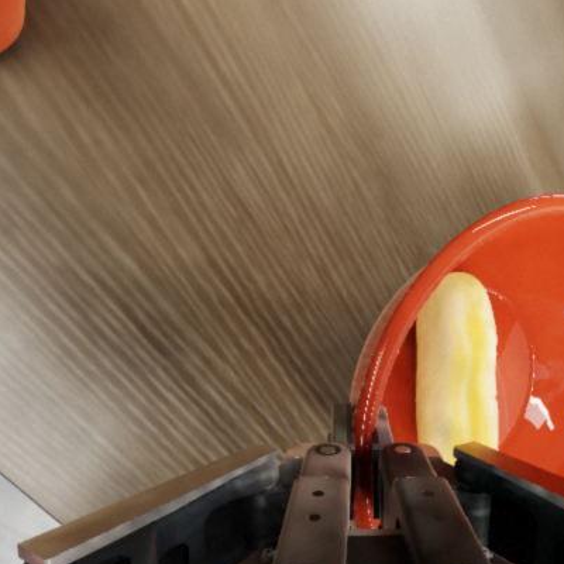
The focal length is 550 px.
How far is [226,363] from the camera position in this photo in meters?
0.24

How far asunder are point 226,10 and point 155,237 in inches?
3.56

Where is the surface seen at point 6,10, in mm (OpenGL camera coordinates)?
(-74, 73, -163)

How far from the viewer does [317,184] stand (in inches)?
9.58

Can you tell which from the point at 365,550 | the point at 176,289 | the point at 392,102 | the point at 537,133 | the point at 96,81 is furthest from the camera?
the point at 537,133

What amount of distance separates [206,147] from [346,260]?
0.08 metres

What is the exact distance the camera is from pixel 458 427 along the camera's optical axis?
0.20 metres

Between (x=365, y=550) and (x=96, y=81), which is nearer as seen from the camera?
(x=365, y=550)

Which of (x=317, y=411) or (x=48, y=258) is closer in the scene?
(x=48, y=258)

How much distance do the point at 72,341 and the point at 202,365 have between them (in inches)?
1.99

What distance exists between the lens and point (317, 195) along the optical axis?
0.24 m

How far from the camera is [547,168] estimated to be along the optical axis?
293 mm

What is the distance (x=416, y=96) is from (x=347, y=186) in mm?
55

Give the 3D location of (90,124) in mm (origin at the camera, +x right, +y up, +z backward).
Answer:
(-67, 55, -208)

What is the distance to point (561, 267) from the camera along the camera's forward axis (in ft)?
0.71

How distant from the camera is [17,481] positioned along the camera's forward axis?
0.704 ft

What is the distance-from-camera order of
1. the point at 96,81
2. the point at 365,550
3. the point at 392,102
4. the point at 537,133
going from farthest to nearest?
the point at 537,133
the point at 392,102
the point at 96,81
the point at 365,550

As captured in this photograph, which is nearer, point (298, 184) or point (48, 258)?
point (48, 258)

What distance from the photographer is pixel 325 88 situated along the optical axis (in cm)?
23.8

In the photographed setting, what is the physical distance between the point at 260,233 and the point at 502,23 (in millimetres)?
161

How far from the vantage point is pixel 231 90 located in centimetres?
22.4

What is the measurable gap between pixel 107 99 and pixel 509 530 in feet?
0.62

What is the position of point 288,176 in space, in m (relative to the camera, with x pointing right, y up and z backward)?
(0.003, 0.044, -0.238)
